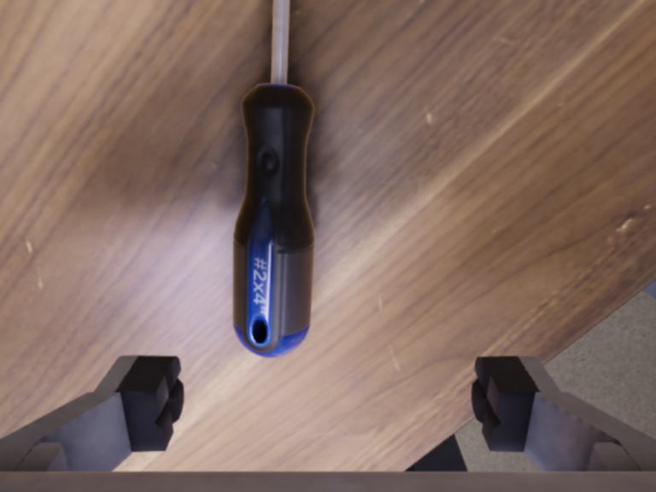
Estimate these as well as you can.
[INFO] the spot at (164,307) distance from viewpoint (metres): 0.23
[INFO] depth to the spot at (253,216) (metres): 0.18
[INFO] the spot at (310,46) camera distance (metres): 0.19
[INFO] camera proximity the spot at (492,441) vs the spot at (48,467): spot at (48,467)
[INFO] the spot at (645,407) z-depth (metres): 1.35
